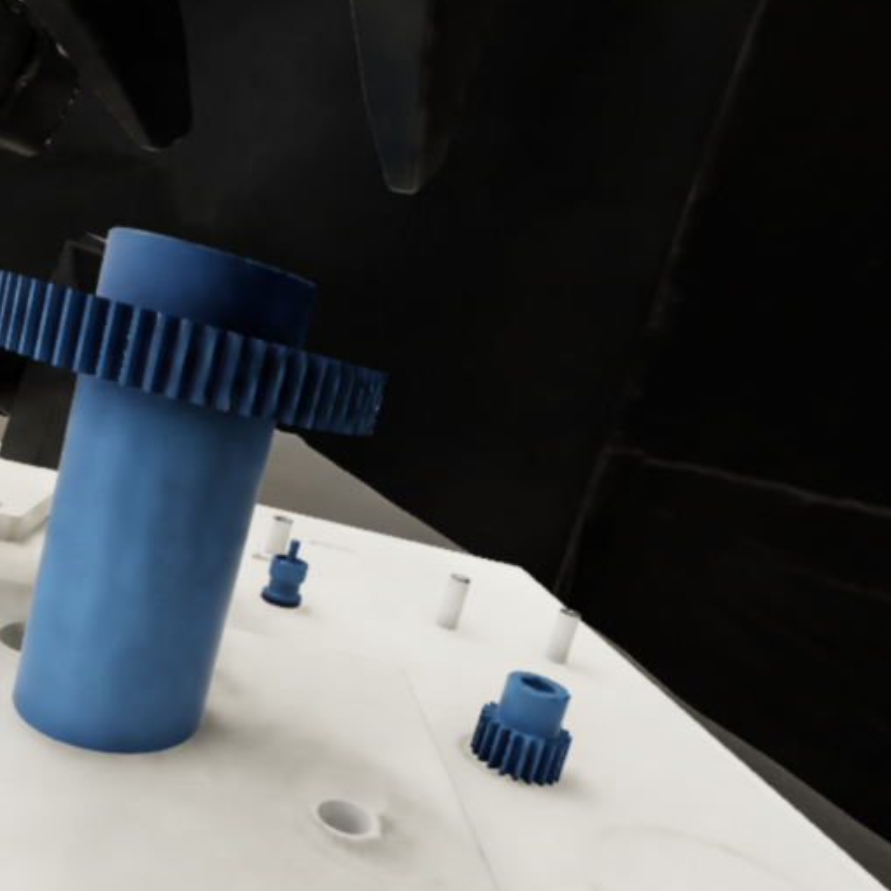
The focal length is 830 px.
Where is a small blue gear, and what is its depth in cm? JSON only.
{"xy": [527, 743], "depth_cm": 19.0}
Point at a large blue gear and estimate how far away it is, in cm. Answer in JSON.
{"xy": [237, 303], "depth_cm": 11.8}
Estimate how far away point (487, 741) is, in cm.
19.6
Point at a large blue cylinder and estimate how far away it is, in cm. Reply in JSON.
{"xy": [100, 638], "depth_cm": 12.7}
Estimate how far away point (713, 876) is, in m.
0.172
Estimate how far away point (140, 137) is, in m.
0.140
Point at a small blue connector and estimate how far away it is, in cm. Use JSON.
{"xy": [293, 573], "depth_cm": 27.0}
